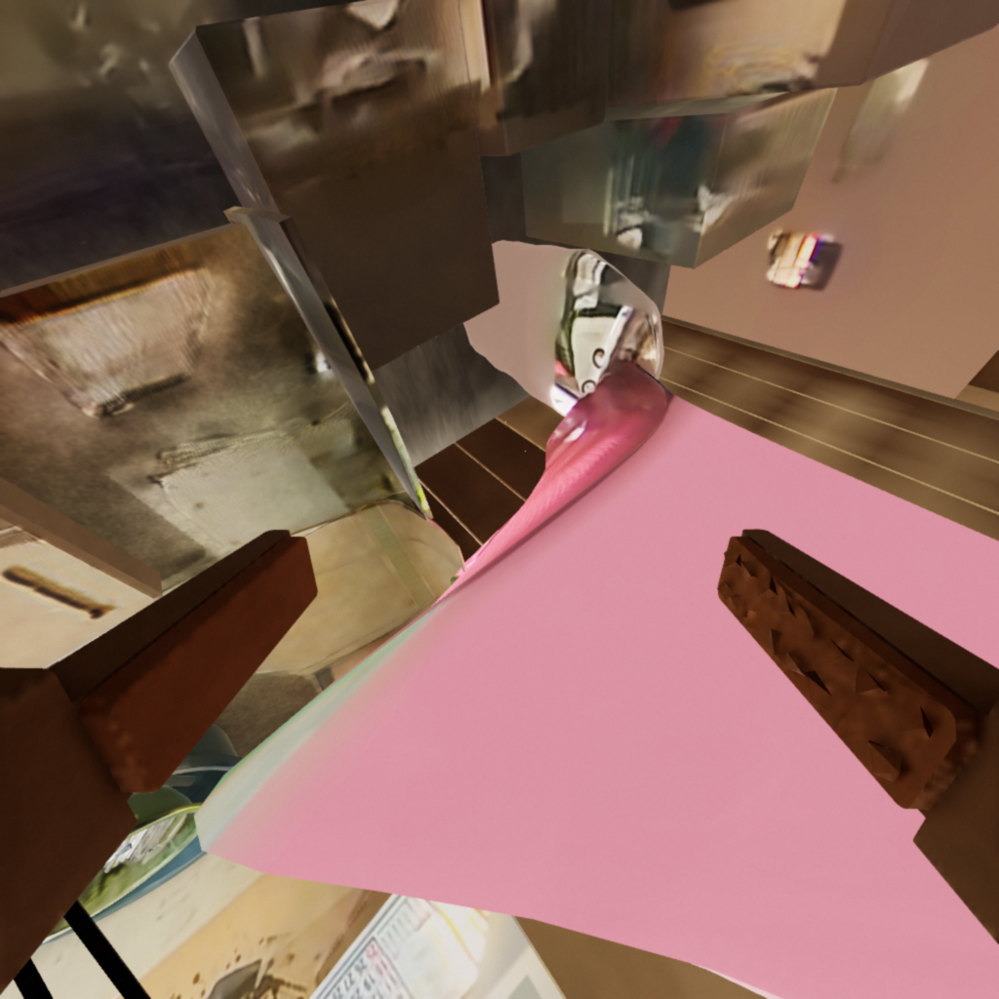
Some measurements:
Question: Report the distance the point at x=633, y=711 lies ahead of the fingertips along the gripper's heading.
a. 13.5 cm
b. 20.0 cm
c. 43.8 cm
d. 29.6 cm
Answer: b

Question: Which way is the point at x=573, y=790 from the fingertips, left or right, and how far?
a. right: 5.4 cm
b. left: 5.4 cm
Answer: a

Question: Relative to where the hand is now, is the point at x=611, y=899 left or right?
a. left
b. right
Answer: b

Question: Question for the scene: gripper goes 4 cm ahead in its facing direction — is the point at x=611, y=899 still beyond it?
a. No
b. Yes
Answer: b

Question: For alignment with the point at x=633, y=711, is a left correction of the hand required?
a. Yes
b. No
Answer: b

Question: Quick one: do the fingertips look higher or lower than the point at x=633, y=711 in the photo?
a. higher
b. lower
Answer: a

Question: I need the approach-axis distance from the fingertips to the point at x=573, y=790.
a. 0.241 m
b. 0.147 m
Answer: b

